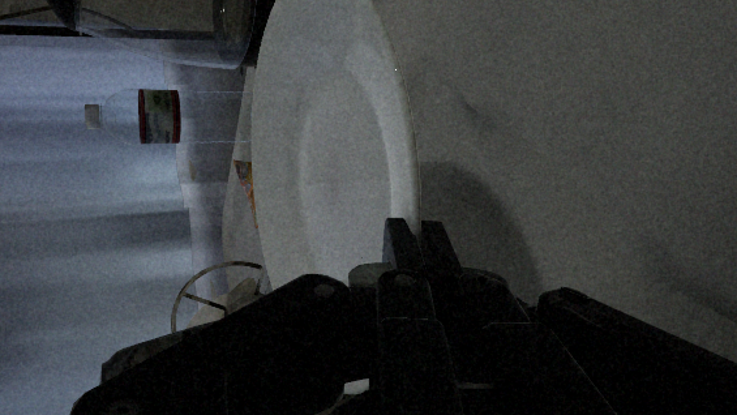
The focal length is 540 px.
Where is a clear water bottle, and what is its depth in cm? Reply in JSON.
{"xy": [231, 112], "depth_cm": 64.3}
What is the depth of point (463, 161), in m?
0.283
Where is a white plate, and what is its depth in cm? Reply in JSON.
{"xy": [312, 82], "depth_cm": 25.0}
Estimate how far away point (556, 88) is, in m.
0.224
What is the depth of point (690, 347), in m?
0.104
